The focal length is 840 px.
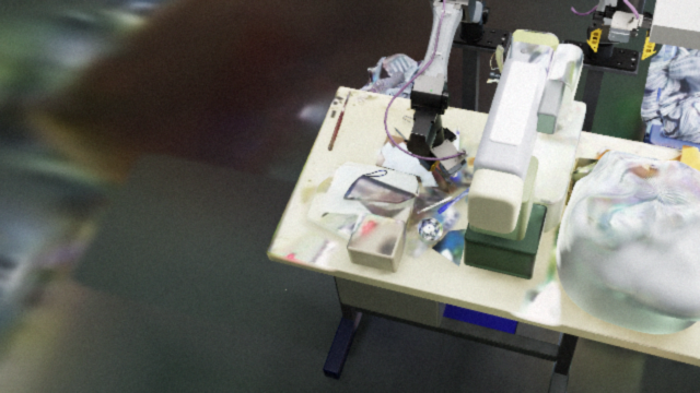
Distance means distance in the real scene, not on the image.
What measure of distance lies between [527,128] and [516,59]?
0.190 metres

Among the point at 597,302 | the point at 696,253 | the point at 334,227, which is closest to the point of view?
the point at 696,253

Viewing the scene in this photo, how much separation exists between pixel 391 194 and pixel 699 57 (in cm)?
85.5

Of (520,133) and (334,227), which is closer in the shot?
(520,133)

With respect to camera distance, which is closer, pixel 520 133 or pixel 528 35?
pixel 520 133

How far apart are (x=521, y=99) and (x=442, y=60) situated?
0.802ft

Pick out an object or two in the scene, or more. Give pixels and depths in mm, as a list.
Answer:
- white slab (337,221): 2030 mm
- beige box (384,248): 1921 mm
- pouch (370,190): 2059 mm
- sewing machine (522,140): 1679 mm

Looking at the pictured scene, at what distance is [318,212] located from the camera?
205.1 cm

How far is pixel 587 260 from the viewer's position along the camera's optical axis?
5.629 feet

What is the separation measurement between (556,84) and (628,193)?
0.887ft

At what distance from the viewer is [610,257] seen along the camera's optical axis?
168.5cm

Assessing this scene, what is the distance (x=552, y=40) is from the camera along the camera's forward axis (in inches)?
72.46

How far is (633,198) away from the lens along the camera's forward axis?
1.706m

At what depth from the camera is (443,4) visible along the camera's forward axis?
1.912 meters

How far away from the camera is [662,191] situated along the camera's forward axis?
1.707 meters

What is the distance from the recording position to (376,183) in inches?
81.52

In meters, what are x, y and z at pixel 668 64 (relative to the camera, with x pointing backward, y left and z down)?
(-2.199, -0.834, -0.345)

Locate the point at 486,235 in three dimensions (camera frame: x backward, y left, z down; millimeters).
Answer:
(-1861, -302, 86)
